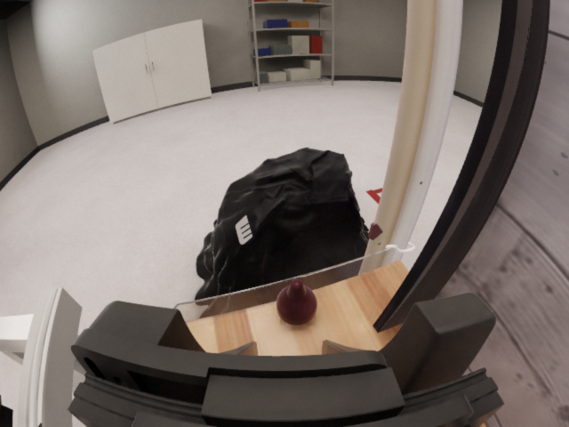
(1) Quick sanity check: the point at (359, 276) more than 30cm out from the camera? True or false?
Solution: False.
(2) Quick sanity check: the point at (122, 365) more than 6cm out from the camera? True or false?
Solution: False.
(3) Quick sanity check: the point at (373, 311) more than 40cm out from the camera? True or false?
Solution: False.
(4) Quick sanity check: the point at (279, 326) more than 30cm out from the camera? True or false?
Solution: False.
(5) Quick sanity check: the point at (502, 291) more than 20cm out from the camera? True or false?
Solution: False.
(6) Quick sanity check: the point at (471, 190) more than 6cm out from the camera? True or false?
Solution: True.
